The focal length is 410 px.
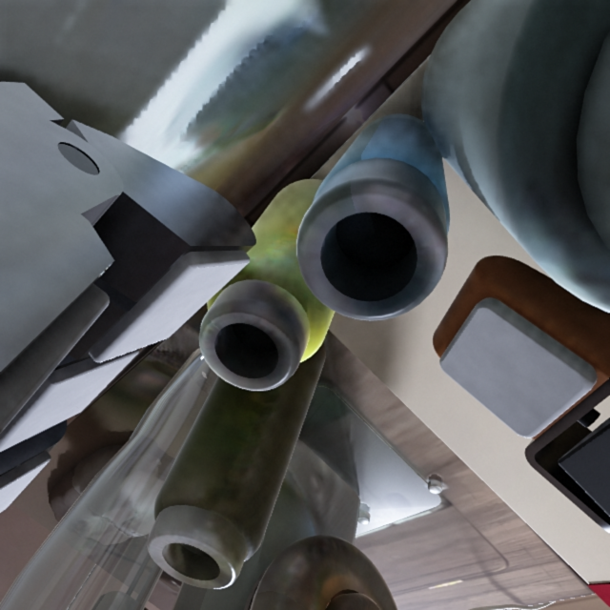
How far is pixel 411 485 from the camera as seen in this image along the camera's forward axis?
15.72 inches

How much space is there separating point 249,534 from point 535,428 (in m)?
0.152

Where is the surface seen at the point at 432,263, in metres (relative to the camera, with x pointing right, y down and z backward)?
(0.027, -0.009, -0.088)

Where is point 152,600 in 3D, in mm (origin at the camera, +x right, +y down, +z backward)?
(-244, 472, -658)

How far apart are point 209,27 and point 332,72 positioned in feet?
0.692

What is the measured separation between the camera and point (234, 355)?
0.473 feet

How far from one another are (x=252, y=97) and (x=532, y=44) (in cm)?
12.9

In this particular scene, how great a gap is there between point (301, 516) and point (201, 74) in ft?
1.131

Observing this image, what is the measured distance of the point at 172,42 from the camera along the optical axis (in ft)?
0.252

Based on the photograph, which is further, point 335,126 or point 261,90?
point 335,126

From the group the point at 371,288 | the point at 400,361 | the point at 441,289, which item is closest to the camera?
the point at 371,288

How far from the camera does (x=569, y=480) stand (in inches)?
3.42

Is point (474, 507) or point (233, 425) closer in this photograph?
point (233, 425)

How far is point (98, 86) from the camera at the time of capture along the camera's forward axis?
0.227 feet

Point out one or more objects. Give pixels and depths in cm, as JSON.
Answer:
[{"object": "dark olive tapered cylinder", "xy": [224, 490], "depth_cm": 18.8}, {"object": "blue cylinder", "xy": [361, 205], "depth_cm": 8.5}]

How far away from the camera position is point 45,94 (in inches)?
2.37

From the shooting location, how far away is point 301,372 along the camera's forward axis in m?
0.270

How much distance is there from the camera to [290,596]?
0.237m
